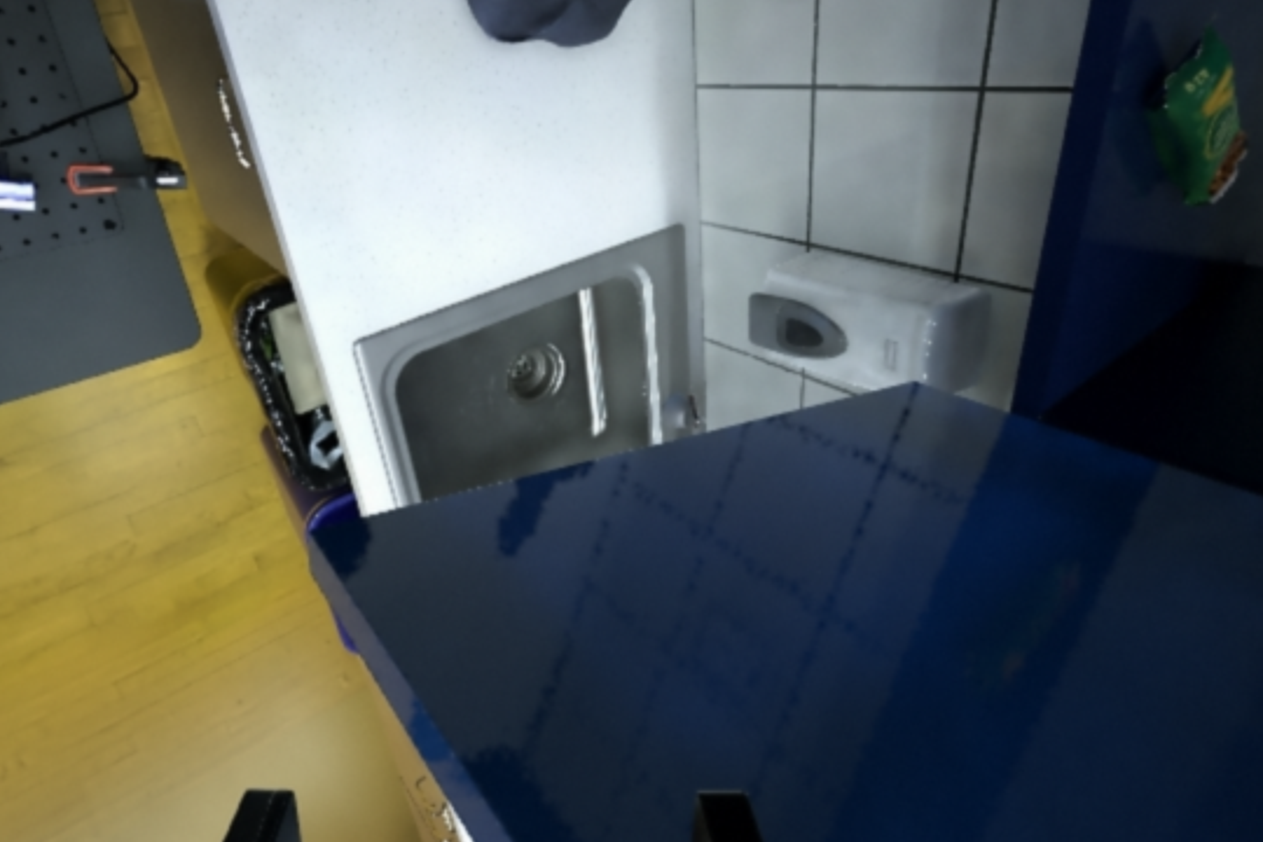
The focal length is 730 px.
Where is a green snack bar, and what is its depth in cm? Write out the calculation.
Position in the image: (1182, 139)
Endpoints: (1148, 122), (1236, 103)
Size in the image = sqrt((1236 - 1148)**2 + (122 - 103)**2) = 90 px
Physical size ~ 5.0 cm
Distance = focal length * physical size / size in the image = 730 * 5.0 / 90 = 40.6 cm
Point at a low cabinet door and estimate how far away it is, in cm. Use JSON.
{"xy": [190, 111], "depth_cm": 117.4}
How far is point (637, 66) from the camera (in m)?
0.99
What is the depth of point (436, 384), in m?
1.12
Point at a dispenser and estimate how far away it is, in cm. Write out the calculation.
Position in the image: (765, 319)
Endpoints: (748, 313), (846, 346)
Size in the image = sqrt((846 - 748)**2 + (346 - 313)**2) = 103 px
Physical size ~ 13.5 cm
Distance = focal length * physical size / size in the image = 730 * 13.5 / 103 = 95.7 cm
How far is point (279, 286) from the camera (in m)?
1.18
